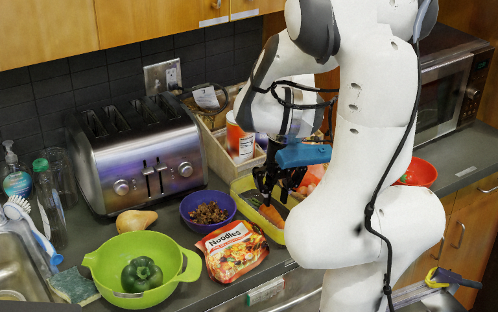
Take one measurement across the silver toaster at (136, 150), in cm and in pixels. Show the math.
Actual size ~ 28.8 cm
Opposite edges: (126, 100), (149, 206)
Size in pixels = sqrt((149 - 126)**2 + (206 - 100)**2) = 108 px
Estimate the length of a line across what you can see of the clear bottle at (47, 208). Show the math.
Actual size ~ 5.0 cm
Opposite edges: (39, 210), (61, 205)
Size in pixels = sqrt((61 - 39)**2 + (210 - 205)**2) = 23 px
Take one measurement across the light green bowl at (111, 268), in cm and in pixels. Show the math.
Actual size ~ 19.2 cm
Opposite edges: (99, 292), (177, 244)
Size in pixels = sqrt((177 - 99)**2 + (292 - 244)**2) = 92 px
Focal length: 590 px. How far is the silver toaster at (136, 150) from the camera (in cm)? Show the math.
Distance = focal length * actual size / size in pixels = 590 * 28.8 / 108 = 157.3 cm
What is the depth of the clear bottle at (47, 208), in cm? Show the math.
Distance = focal length * actual size / size in pixels = 590 * 5.0 / 23 = 128.3 cm
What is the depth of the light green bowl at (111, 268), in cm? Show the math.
Distance = focal length * actual size / size in pixels = 590 * 19.2 / 92 = 123.1 cm
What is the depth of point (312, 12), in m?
0.772
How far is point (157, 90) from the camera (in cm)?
165.9
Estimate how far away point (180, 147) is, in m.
1.448
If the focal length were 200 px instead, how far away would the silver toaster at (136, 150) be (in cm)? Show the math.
Distance = focal length * actual size / size in pixels = 200 * 28.8 / 108 = 53.3 cm
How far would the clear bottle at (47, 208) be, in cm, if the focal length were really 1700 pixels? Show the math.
Distance = focal length * actual size / size in pixels = 1700 * 5.0 / 23 = 369.6 cm
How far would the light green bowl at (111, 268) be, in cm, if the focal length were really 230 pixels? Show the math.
Distance = focal length * actual size / size in pixels = 230 * 19.2 / 92 = 48.0 cm
